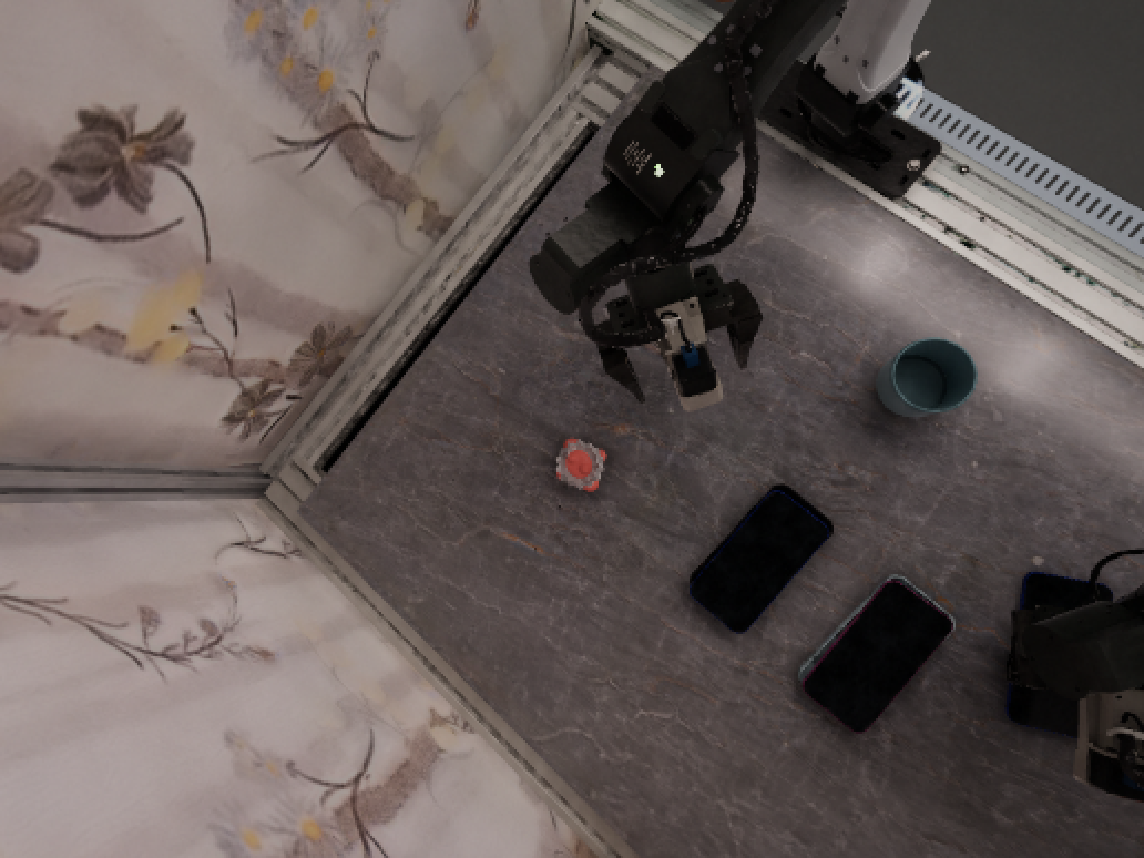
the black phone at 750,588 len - 5.8 inches
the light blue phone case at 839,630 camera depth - 29.5 inches
